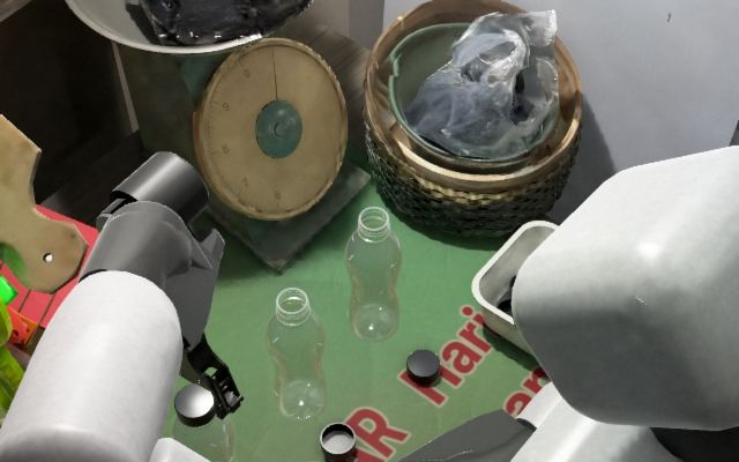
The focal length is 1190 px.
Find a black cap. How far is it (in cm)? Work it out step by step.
Location: (427, 360)
Edge pixels: (423, 348), (423, 384)
Apparent span = 384 - 348 = 36 px
Physical span ≈ 4.3 cm
Depth = focal length × physical span / apparent span = 1190 × 4.3 / 36 = 142.1 cm
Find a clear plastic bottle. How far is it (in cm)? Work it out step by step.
Location: (373, 262)
Edge pixels: (347, 274), (399, 274)
Apparent span = 399 - 347 = 52 px
Physical span ≈ 5.8 cm
Depth = focal length × physical span / apparent span = 1190 × 5.8 / 52 = 132.7 cm
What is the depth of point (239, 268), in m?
1.517
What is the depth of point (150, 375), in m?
0.683
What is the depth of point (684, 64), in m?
1.460
